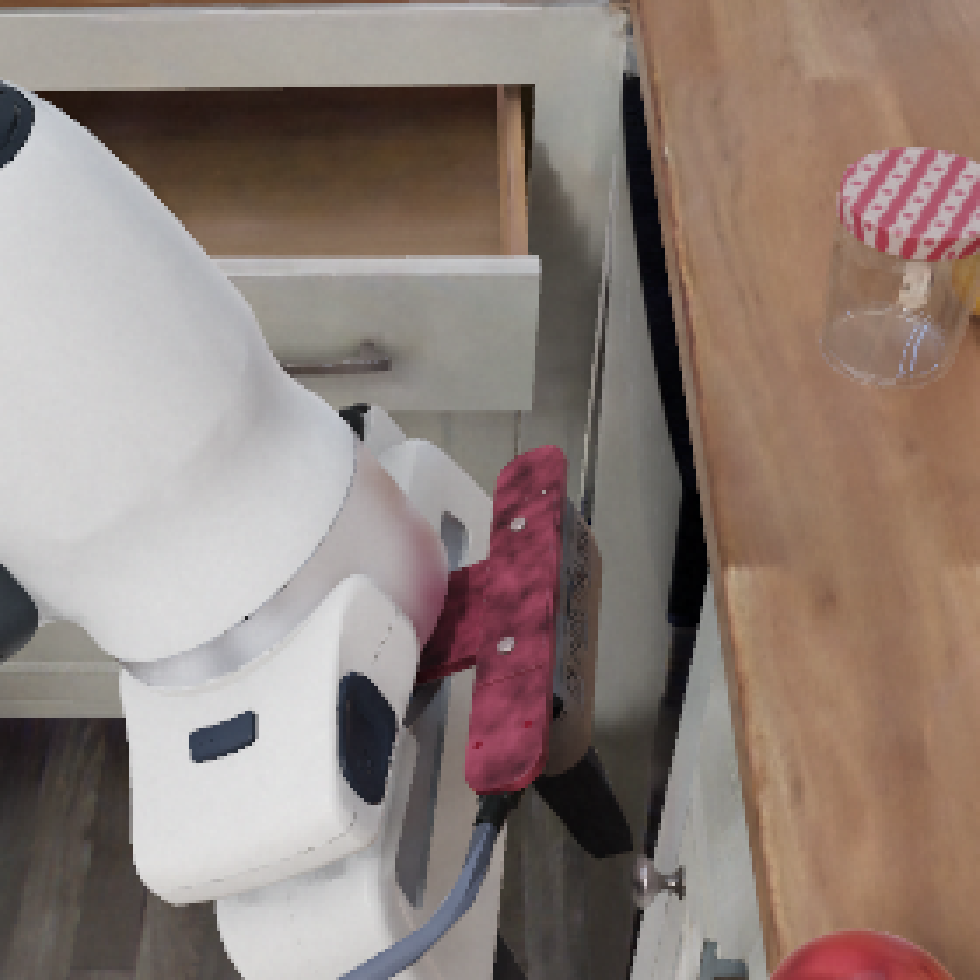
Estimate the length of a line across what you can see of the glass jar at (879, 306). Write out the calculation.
Real size ≈ 7.5 cm
Opposite edges: (822, 296), (969, 323)
Size in pixels = √((969 − 822)² + (323 − 296)²) = 149 px
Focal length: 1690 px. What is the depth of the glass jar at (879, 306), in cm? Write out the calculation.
Distance = focal length × real size ÷ size in pixels = 1690 × 7.5 ÷ 149 = 85.1 cm
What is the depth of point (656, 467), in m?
1.02
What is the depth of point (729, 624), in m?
0.79
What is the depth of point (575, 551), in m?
0.46
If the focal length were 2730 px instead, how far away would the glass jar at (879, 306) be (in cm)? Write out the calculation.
Distance = focal length × real size ÷ size in pixels = 2730 × 7.5 ÷ 149 = 137.4 cm
